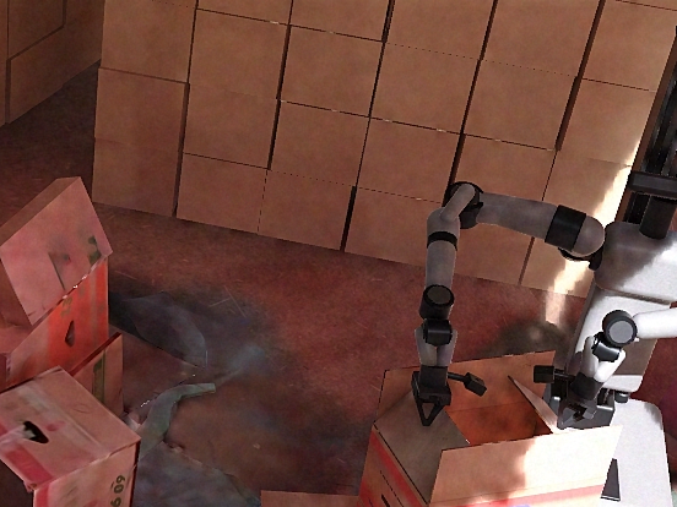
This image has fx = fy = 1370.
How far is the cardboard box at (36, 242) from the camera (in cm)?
320.6
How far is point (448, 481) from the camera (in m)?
2.717
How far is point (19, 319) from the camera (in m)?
3.033
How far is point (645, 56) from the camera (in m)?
3.769
